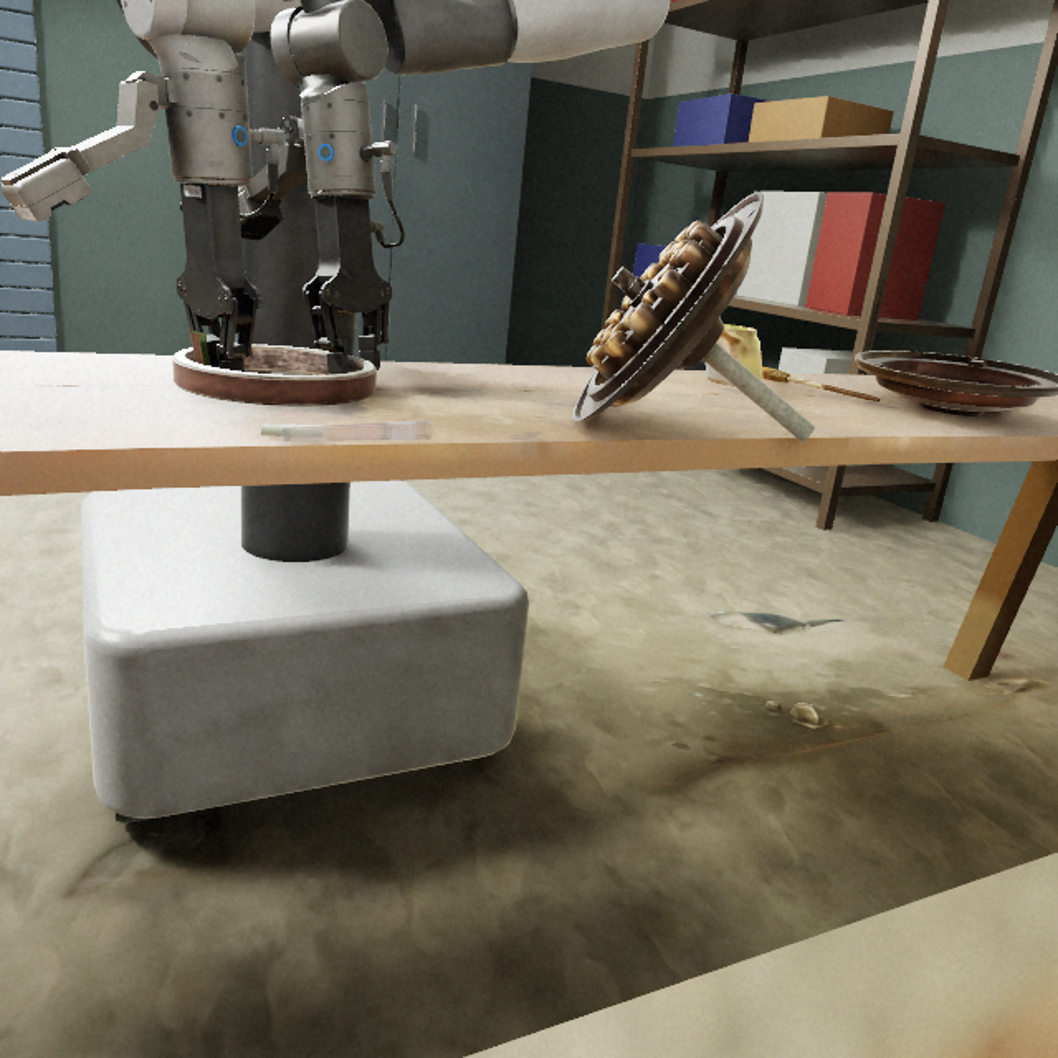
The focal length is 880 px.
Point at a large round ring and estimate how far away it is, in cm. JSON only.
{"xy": [232, 387], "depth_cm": 66.6}
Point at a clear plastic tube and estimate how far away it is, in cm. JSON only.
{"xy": [394, 433], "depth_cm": 60.2}
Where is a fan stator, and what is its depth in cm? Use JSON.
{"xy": [657, 338], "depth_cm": 63.8}
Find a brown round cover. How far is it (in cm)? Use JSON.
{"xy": [913, 371], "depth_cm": 107.3}
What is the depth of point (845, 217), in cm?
227.5
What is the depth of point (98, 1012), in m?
0.742
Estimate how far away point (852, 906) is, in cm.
95.6
